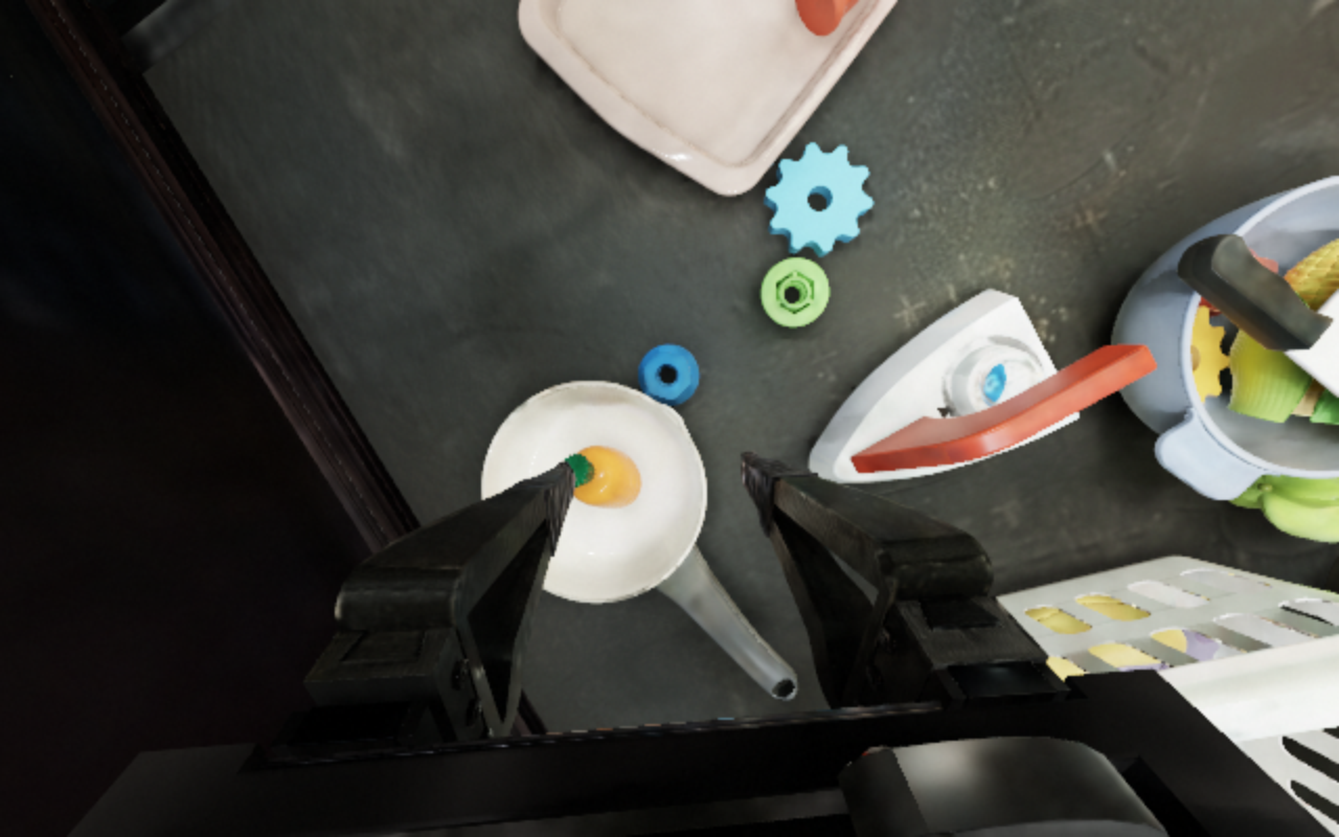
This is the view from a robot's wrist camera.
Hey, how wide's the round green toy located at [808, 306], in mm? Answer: 34 mm.
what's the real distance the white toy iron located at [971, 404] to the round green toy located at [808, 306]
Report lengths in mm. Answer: 89 mm.
